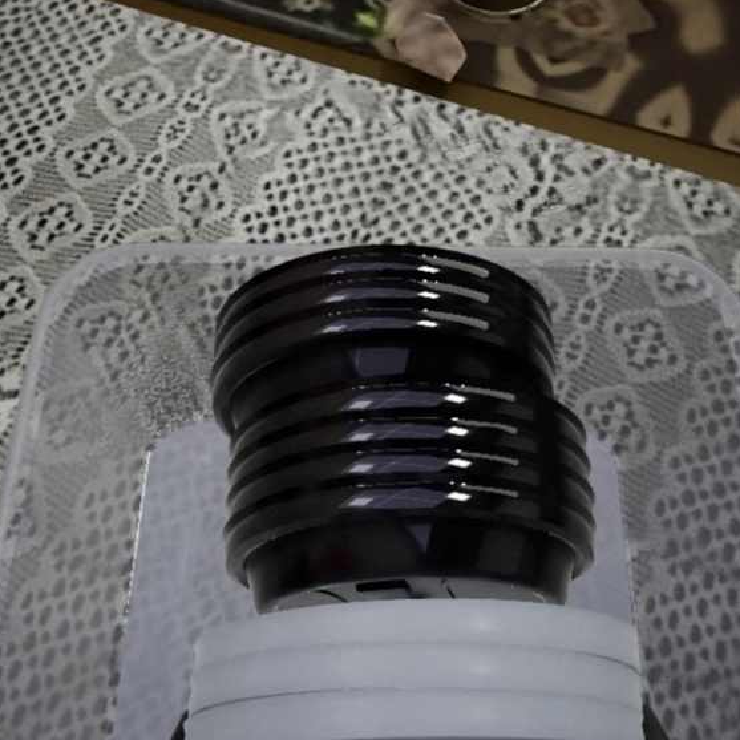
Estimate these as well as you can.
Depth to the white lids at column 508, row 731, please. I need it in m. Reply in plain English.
The white lids at column 508, row 731 sits about 0.141m away.
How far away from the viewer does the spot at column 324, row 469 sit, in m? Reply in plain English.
Approximately 0.187m.
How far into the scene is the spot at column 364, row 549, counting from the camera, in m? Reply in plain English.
Roughly 0.184m.
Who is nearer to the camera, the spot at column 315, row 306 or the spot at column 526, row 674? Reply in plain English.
The spot at column 526, row 674.
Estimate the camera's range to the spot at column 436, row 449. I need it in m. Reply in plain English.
0.185m.
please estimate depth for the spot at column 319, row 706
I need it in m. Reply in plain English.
Its depth is about 0.144m.
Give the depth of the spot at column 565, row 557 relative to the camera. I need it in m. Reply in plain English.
It's about 0.201m away.
